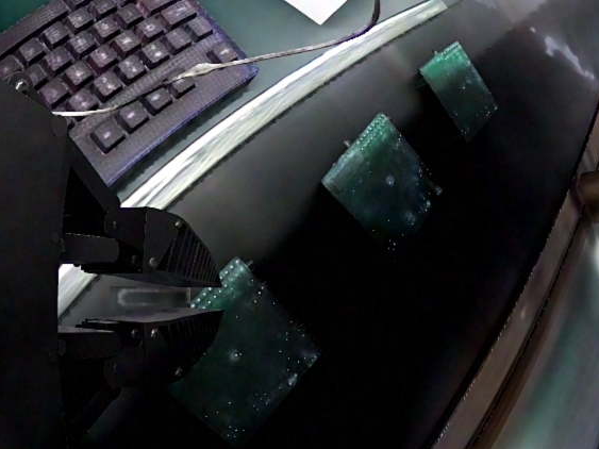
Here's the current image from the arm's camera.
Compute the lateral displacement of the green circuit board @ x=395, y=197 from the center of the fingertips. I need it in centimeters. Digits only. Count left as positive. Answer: -8.8
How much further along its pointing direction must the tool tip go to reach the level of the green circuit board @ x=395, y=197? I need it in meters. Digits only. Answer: 0.151
